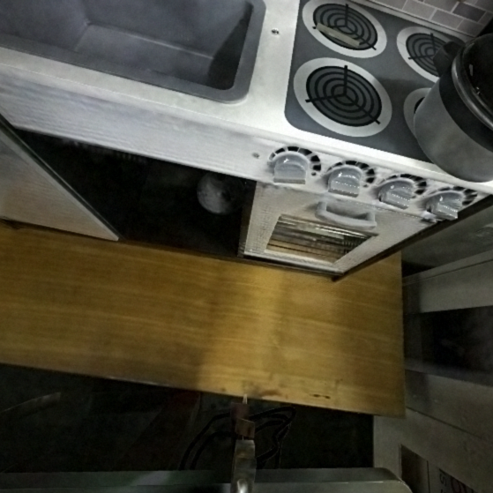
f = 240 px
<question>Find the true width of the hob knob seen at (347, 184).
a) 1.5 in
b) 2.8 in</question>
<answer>a) 1.5 in</answer>
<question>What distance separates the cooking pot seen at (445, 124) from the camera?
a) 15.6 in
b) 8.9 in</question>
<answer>b) 8.9 in</answer>
